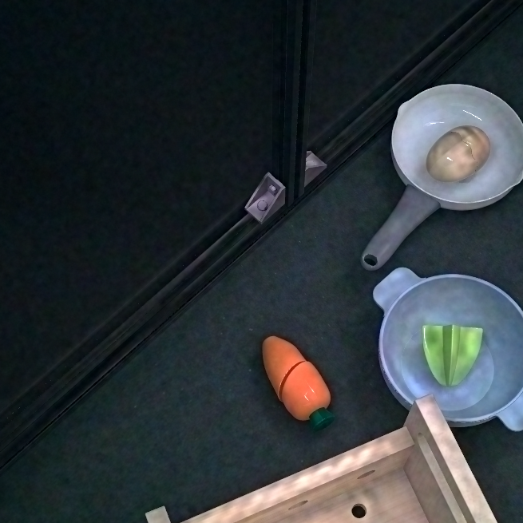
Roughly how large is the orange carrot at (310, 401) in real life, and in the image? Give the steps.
Physical span ≈ 5.1 cm
Edges: (290, 372), (327, 427)
Span in the image = √((327 - 290)² + (427 - 372)²) = 66 px
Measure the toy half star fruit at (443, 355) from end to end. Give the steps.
Physical span ≈ 4.0 cm
Edges: (425, 356), (477, 355)
Span in the image = √((477 - 425)² + (356 - 355)²) = 52 px
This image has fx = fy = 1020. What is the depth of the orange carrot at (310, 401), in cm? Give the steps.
Distance = focal length · physical span / span in the image = 1020 · 5.1 / 66 = 78.8 cm
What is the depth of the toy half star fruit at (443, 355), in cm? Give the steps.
Distance = focal length · physical span / span in the image = 1020 · 4.0 / 52 = 78.5 cm
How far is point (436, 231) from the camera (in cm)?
86.7
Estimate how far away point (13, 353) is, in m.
0.706
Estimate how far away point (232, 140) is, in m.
0.736
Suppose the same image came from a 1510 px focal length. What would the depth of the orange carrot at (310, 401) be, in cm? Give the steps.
Distance = focal length · physical span / span in the image = 1510 · 5.1 / 66 = 116.7 cm
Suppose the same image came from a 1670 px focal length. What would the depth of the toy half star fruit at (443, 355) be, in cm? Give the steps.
Distance = focal length · physical span / span in the image = 1670 · 4.0 / 52 = 128.5 cm
